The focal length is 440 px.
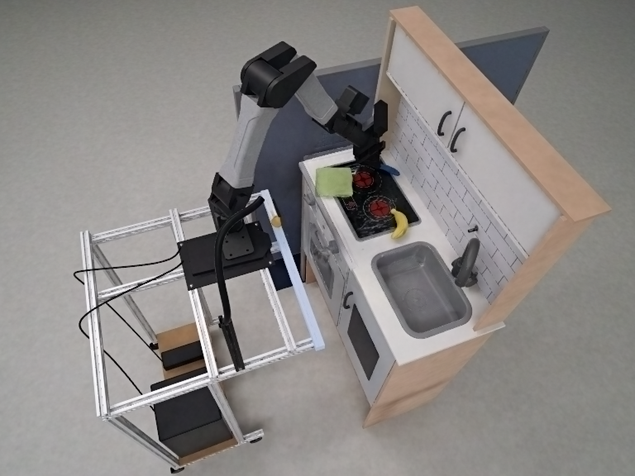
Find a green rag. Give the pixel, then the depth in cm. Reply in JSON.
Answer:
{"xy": [332, 188], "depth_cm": 124.8}

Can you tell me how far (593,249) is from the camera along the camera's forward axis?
2022 millimetres

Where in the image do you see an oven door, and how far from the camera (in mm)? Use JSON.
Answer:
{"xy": [332, 285], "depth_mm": 1373}

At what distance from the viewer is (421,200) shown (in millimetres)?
1255

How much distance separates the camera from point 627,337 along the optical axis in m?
1.775

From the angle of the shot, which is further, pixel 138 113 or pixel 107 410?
pixel 138 113

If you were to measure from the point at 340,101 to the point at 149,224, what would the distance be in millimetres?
577

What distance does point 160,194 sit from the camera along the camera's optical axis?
2.112 m

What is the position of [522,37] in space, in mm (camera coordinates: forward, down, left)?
(1408, -636, -651)

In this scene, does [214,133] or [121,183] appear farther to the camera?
[214,133]

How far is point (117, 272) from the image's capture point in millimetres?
1860

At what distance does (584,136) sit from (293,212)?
1.812 m

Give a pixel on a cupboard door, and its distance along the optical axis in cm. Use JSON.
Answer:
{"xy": [520, 219], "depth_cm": 79.6}

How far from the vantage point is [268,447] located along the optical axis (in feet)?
4.901

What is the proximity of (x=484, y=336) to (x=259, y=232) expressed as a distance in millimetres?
612

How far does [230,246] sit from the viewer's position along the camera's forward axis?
3.464 feet

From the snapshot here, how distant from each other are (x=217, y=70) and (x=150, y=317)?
5.346 ft

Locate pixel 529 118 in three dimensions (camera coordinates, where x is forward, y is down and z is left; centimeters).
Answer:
(253.9, -68.3, -121.3)

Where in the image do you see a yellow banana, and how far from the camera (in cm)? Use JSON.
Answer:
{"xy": [403, 228], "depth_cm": 115.3}

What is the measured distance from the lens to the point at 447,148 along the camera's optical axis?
3.145 feet

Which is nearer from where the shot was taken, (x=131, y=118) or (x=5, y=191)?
(x=5, y=191)
